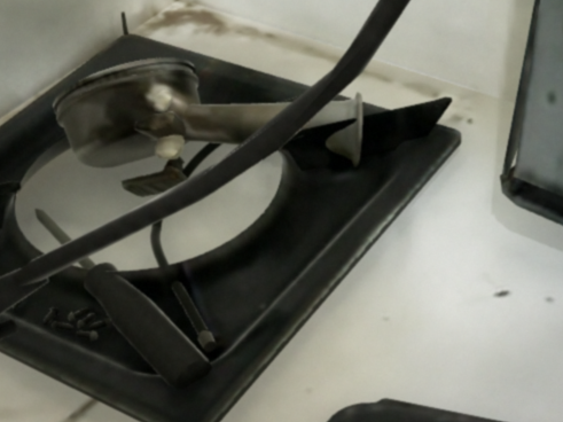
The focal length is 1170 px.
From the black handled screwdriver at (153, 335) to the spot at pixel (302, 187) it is 12.0 centimetres.
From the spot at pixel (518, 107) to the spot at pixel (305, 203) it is 12.2 centimetres.
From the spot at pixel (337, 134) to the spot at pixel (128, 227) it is 26.5 centimetres.
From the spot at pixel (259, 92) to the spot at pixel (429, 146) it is 10.3 centimetres.
